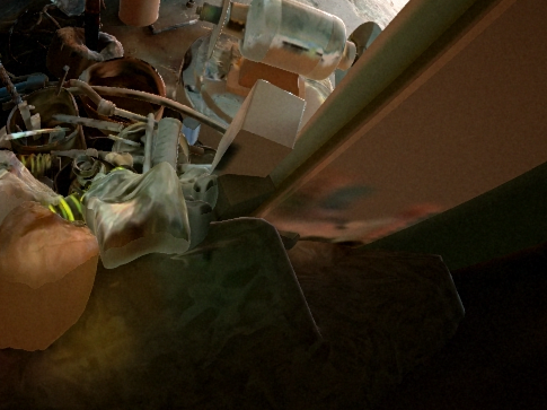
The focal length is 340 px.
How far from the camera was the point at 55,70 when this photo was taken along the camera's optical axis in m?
0.684

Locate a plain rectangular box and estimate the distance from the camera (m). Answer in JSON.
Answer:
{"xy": [238, 150], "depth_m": 0.410}

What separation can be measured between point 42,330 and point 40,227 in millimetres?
117

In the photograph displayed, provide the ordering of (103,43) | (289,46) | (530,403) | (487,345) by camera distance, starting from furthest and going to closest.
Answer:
(103,43) → (289,46) → (487,345) → (530,403)

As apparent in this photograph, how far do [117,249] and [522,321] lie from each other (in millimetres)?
567

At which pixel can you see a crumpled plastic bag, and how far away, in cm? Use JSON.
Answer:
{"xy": [125, 218], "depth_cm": 36.1}

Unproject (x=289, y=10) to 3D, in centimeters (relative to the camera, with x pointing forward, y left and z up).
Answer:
(57.8, -3.4, 36.7)

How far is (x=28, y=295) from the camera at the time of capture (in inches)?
11.36

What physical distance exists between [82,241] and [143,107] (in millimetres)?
465

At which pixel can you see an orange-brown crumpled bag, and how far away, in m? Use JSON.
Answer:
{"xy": [54, 262], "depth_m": 0.301}

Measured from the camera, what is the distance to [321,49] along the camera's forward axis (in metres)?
0.618

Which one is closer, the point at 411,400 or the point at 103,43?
the point at 411,400

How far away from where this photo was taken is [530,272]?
0.558 metres

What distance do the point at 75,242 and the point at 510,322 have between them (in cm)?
60.6

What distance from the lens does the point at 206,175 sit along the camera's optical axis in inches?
19.30

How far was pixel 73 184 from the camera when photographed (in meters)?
0.486

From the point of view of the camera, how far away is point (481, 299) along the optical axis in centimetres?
59.2

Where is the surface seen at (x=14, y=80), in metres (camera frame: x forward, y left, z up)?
(0.638, 0.644, 0.302)

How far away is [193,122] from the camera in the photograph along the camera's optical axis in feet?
2.367

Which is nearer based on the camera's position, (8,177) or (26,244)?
(26,244)
